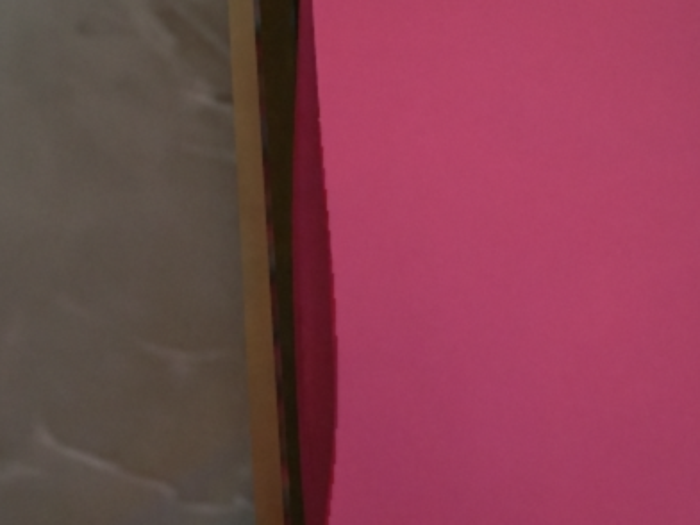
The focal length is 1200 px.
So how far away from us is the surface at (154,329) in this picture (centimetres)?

I'd estimate 18.9 centimetres.

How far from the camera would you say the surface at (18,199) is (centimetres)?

That's 19.6 centimetres.

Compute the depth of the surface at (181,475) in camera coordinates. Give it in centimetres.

About 18.2 centimetres from the camera.

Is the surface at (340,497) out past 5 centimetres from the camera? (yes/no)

Yes

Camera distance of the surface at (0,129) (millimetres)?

Maybe 200 millimetres.

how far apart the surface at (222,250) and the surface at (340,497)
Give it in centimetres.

About 8.6 centimetres apart.

